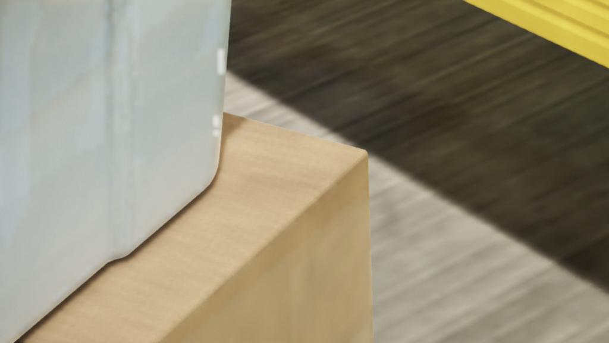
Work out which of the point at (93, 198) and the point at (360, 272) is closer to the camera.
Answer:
The point at (93, 198)
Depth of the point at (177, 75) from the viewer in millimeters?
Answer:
838 mm
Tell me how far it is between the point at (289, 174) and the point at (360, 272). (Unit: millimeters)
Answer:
72 mm
